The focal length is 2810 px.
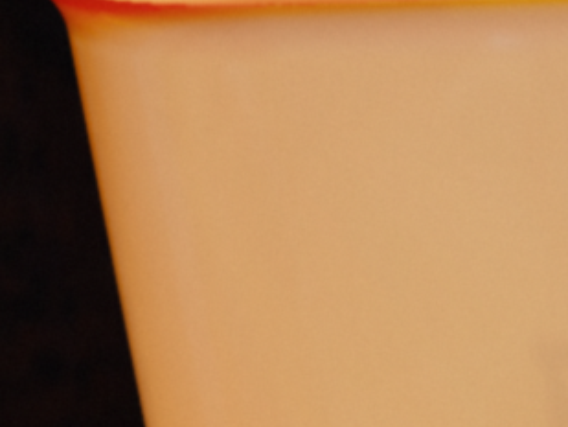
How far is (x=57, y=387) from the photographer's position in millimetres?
909

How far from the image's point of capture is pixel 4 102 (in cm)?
89.0

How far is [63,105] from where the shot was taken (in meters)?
0.880

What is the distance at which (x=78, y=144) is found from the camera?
88.1cm

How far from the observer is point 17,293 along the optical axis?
0.907 m

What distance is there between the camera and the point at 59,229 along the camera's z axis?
0.893 m

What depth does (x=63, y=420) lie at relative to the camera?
2.989 ft
